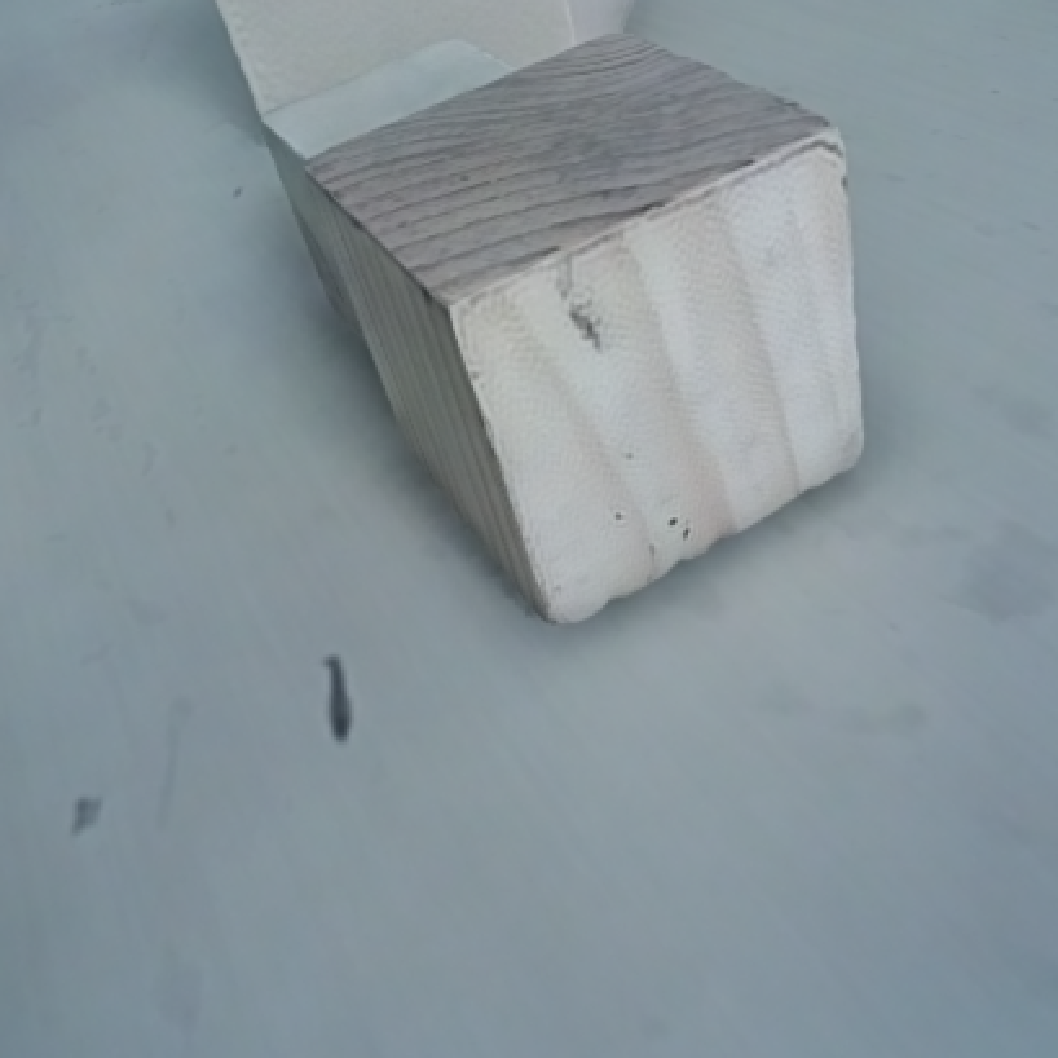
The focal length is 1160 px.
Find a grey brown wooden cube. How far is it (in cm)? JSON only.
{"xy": [552, 231], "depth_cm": 12.1}
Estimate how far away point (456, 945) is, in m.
0.116
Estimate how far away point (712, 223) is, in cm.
12.4
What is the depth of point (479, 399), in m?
0.121
